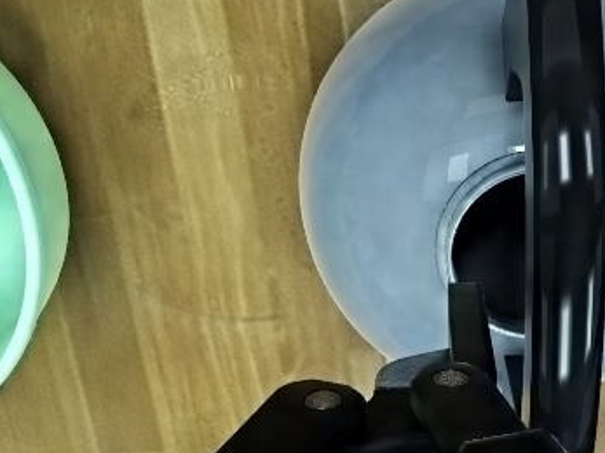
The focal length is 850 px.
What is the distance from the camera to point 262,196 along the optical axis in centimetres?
31.2

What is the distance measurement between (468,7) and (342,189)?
59 mm

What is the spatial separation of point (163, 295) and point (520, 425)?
235mm

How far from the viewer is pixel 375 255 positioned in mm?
230

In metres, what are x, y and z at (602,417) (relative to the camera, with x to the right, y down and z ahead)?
(0.118, 0.075, 0.319)

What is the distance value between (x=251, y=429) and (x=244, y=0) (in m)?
0.21

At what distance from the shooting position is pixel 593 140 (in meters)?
0.15

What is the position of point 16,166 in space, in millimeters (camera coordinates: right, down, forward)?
(-83, -17, 261)

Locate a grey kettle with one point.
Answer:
(553, 185)

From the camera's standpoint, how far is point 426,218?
0.22 m

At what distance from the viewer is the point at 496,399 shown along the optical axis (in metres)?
0.12

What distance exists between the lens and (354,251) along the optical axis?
9.29 inches

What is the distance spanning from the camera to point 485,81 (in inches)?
8.41

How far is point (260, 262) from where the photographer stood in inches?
12.58
